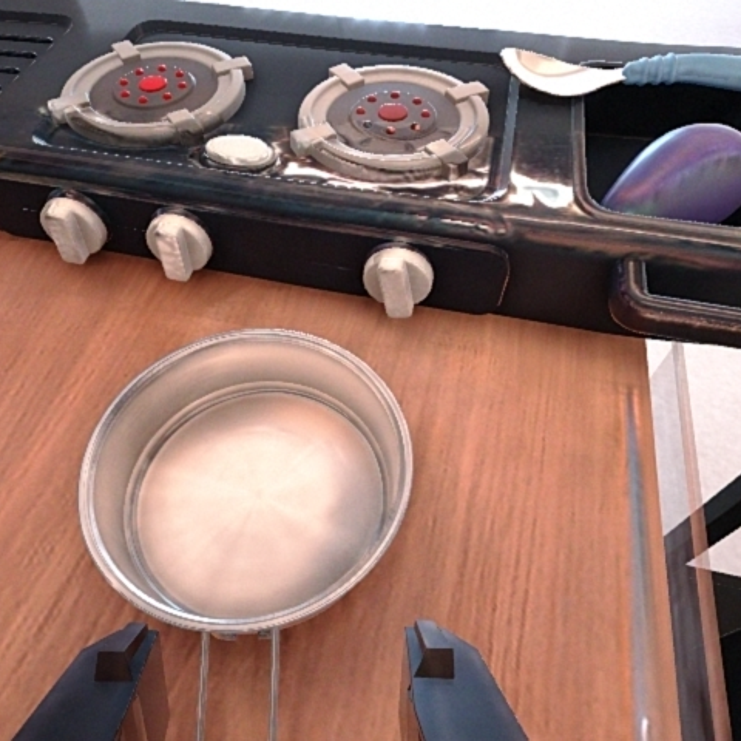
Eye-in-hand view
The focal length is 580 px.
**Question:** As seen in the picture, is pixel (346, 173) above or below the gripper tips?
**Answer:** Above

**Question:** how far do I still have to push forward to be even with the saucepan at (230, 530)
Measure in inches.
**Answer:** Around 3.1 inches

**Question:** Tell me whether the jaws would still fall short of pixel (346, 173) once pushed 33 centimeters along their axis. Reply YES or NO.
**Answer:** NO

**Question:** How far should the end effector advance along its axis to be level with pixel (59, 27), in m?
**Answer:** Around 0.282 meters

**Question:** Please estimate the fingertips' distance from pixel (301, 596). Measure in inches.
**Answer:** Around 2.8 inches

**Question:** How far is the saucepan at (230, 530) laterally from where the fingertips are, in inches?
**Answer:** Left by 1.0 inches

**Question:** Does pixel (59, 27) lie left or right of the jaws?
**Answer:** Left

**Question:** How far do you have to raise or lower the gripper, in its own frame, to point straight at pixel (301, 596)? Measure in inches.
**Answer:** Down by 1.5 inches

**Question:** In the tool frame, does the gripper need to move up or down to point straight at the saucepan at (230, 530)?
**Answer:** Down

